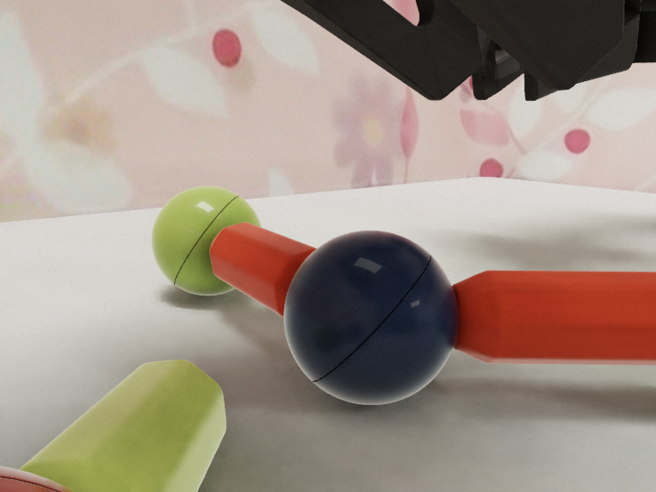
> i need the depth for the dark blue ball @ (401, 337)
10.4 centimetres
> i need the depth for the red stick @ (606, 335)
11.1 centimetres
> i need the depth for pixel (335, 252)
11.1 centimetres
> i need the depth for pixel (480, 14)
8.5 centimetres
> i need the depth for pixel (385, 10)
11.9 centimetres
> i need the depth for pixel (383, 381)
10.6 centimetres
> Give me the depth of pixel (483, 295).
11.3 centimetres
